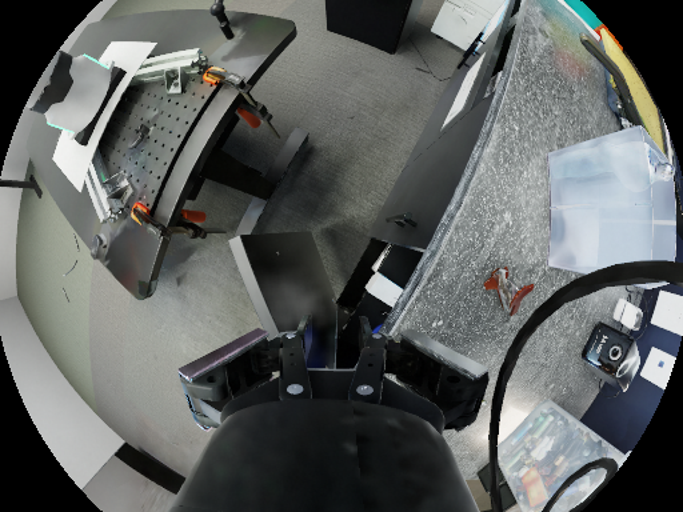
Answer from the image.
(1) What's the depth to the black box at (595,351)?
Solution: 0.218 meters
(2) What's the depth to the white box at (376,284)?
Solution: 0.574 meters
(3) What's the depth to the surface at (562,332)?
Solution: 0.245 meters
(4) What's the depth to the surface at (383,127)?
Solution: 1.029 meters
(5) What's the depth to the surface at (239,267)?
Solution: 0.270 meters
(6) What's the depth to the surface at (471,214)?
Solution: 0.226 meters
(7) Compared with the surface at (416,406), is the surface at (415,263) farther from the camera?
Solution: yes
(8) Q: distance between the black box at (595,351) and the white box at (376,284)?
Solution: 0.502 meters
